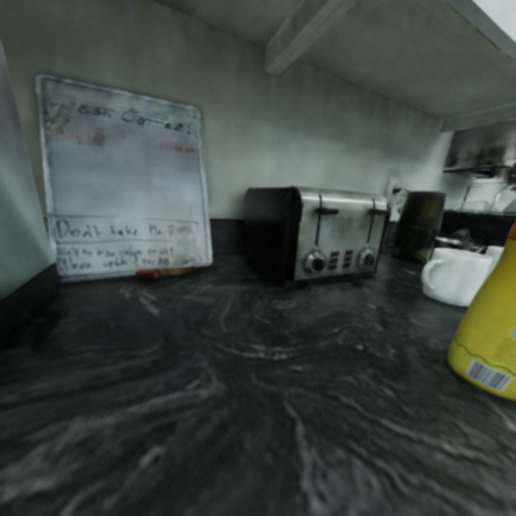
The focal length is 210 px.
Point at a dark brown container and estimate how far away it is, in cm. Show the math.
Position in the image: (412, 247)
Opposite edges: (410, 260), (425, 196)
Apparent span = sqrt((425 - 410)**2 + (260 - 196)**2) = 66 px
Actual span ~ 19.0 cm
Distance from the camera = focal length * actual span / apparent span = 210 * 19.0 / 66 = 60.5 cm
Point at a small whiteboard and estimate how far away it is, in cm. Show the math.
Position in the image: (100, 189)
Opposite edges: (116, 89), (133, 275)
Apparent span = sqrt((133 - 116)**2 + (275 - 89)**2) = 187 px
Actual span ~ 35.6 cm
Distance from the camera = focal length * actual span / apparent span = 210 * 35.6 / 187 = 40.0 cm
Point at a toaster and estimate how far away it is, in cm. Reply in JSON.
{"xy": [353, 230], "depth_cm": 42.1}
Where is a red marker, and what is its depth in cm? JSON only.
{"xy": [168, 273], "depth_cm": 41.1}
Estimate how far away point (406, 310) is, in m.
0.341
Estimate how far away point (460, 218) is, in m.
0.760
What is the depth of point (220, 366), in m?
0.208
